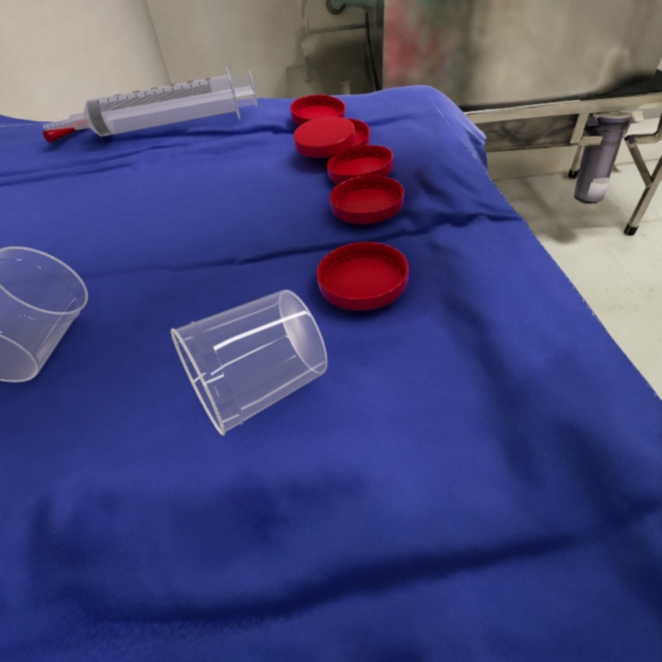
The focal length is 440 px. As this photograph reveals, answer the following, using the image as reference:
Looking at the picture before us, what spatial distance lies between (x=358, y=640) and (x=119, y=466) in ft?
0.388

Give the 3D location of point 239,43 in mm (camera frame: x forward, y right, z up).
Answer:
(1635, -341, 1068)

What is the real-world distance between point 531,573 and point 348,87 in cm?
176.4

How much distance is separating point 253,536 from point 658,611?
13.2 centimetres

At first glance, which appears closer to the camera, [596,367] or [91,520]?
[91,520]

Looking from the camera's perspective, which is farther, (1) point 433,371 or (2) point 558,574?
(1) point 433,371

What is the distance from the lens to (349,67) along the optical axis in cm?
172.8

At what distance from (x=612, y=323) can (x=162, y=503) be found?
4.975 feet

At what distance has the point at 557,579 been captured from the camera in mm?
144

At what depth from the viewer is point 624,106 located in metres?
1.312

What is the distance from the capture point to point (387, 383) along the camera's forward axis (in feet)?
0.689

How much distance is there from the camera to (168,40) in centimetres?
160.8

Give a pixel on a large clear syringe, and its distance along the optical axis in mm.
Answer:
(171,102), 403 mm

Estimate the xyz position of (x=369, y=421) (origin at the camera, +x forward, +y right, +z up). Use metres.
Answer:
(0.196, 0.017, -0.040)

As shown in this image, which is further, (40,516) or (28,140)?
(28,140)

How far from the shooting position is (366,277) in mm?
260

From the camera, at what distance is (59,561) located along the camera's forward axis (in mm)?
163

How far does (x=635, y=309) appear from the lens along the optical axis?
1.396 m
